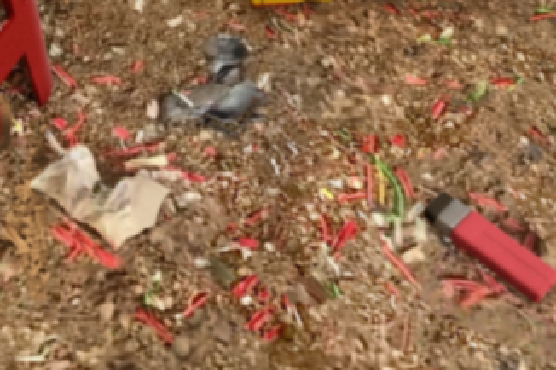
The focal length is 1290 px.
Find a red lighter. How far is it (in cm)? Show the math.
Position in the image: (492, 244)
Edge pixels: (431, 202), (549, 289)
Size in the image = √((549 - 431)² + (289 - 202)²) = 147 px
Physical size ≈ 8.4 cm
Depth = focal length · physical size / size in the image = 1290 · 8.4 / 147 = 73.7 cm
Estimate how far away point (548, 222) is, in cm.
77.6
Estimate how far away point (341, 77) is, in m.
0.83
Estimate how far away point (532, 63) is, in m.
0.86
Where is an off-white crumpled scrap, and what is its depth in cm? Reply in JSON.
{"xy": [113, 207], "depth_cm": 74.2}
